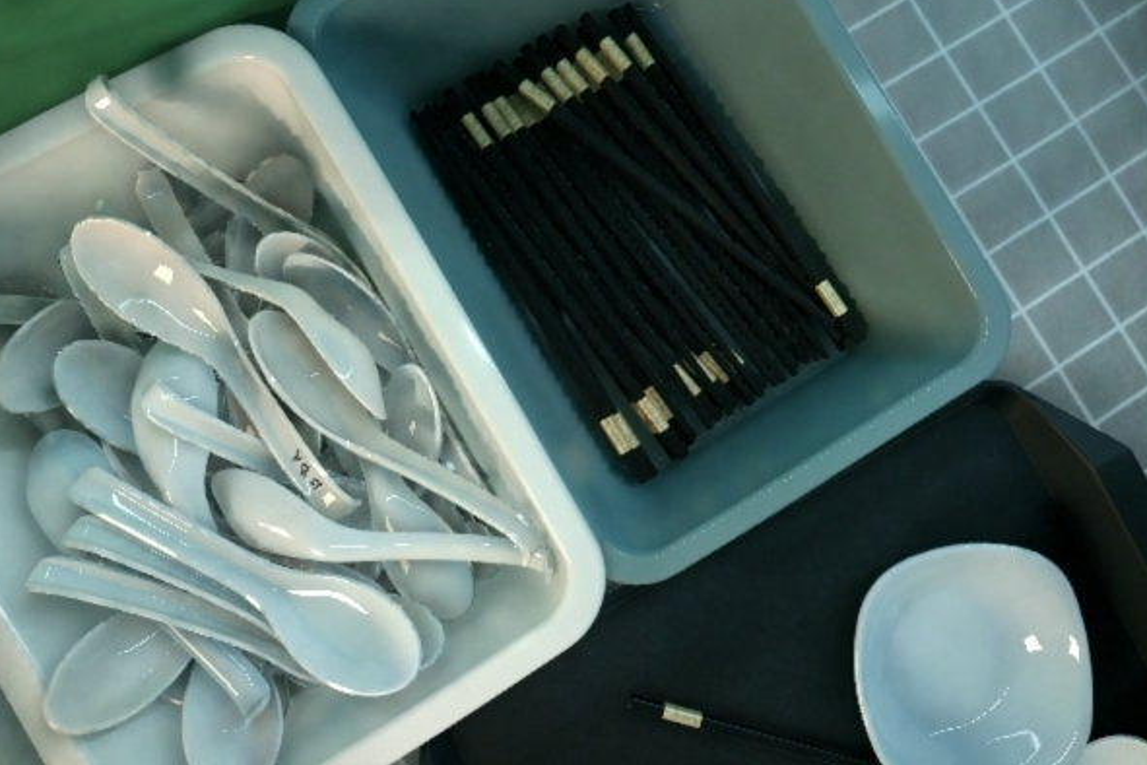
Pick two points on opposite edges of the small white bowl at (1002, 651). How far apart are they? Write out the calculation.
True size: about 12.8 cm
Edges: (856, 690), (1088, 651)
Apparent size = sqrt((1088 - 856)^2 + (690 - 651)^2) = 235 px
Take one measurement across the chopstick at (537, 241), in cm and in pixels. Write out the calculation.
True size: about 23.6 cm
Edges: (434, 102), (690, 445)
Apparent size = sqrt((690 - 434)^2 + (445 - 102)^2) = 428 px
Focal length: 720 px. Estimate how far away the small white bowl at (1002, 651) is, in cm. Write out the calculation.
Depth = focal length * true size / apparent size = 720 * 12.8 / 235 = 39.2 cm
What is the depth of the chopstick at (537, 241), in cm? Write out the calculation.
Depth = focal length * true size / apparent size = 720 * 23.6 / 428 = 39.7 cm
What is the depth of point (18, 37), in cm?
26.3
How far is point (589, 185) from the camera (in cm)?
40.4
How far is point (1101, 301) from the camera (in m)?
0.436
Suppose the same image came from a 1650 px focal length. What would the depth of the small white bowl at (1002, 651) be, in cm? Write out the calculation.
Depth = focal length * true size / apparent size = 1650 * 12.8 / 235 = 89.9 cm
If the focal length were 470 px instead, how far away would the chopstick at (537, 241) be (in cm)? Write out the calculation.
Depth = focal length * true size / apparent size = 470 * 23.6 / 428 = 25.9 cm
